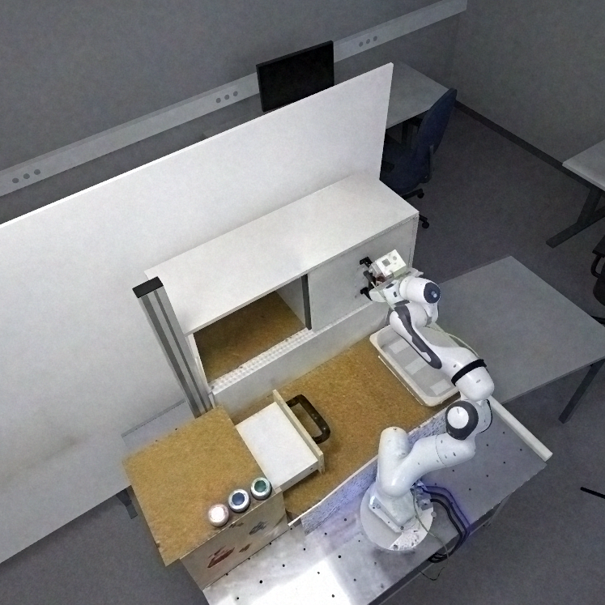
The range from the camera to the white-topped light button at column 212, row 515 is 176 cm.
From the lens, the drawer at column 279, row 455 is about 203 cm away.
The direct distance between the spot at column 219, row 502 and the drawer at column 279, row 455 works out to 30 cm.
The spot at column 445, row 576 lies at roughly 274 cm from the camera.
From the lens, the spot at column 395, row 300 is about 198 cm away.
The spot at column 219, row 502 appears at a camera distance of 182 cm.
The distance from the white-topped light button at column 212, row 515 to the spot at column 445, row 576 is 157 cm.
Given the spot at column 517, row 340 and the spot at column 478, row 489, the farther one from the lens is the spot at column 517, row 340.
